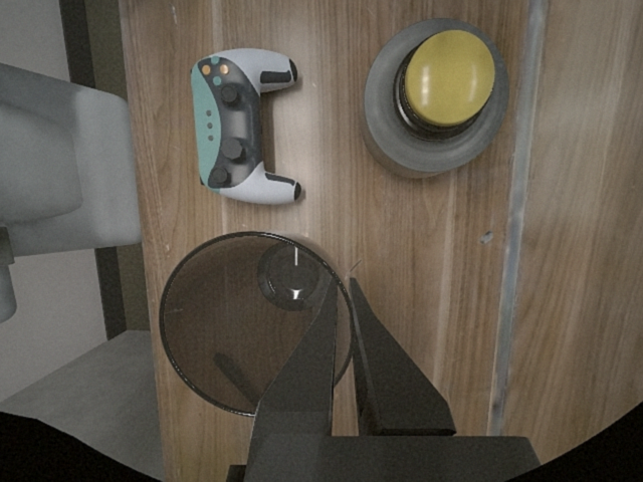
1. Which has the lower depth value, the yellow button at <437, 85> or the game controller at <228, 114>? Answer in a sentence.
From the camera's viewpoint, the closer of the yellow button at <437, 85> and the game controller at <228, 114> is the yellow button.
2. Estimate the extra distance from the camera to pixel <347, 93> compared with pixel <233, 470>. Answer in a sentence.
Pixel <347, 93> sits deeper in the scene than pixel <233, 470>, by 7.3 inches.
3. What depth would a depth sensor at the camera report for pixel <565, 287>? Tell me briefly.
The camera sees pixel <565, 287> at a depth of 11.2 inches.
4. How much is the distance from the game controller at <228, 114> to pixel <235, 7>? Tell me briefly.
The game controller at <228, 114> and pixel <235, 7> are 5.4 inches apart.
5. How far away does pixel <612, 409> sit from the point where this was shot? Tell me briefly.
The picture puts pixel <612, 409> at a depth of 11.8 inches.
6. Check if pixel <252, 58> is closer to camera than pixel <464, 204>.
yes
